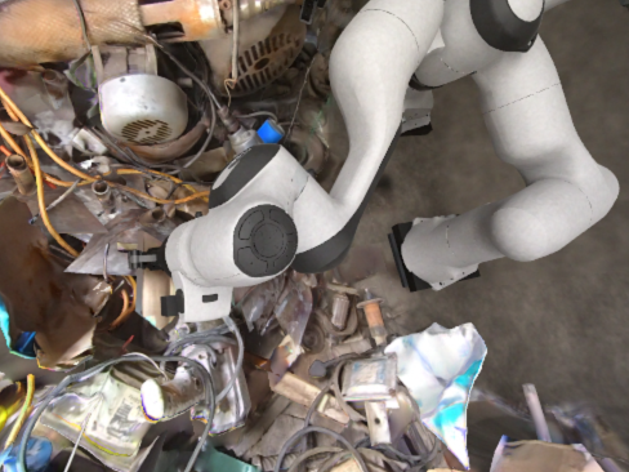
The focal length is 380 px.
Depth reading at the curved brown sheet at pixel 21,257? Answer in meters. Roughly is fine.

0.51 metres.

The silver electric motor at pixel 137,71 — depth? Answer in meters. Roughly is fine.

0.61 metres.

Tell me if point 366,84 is nearer to the camera than 1 metre. Write 1 for yes and 0 for no.

1

What distance is there between the curved brown sheet at pixel 21,257 and point 237,125? Answer in meters. Roughly is fine.

0.45 metres.

Work out how far point 395,351 is from the camera's viewpoint. Answer in meters. Roughly is fine.

0.79 metres.

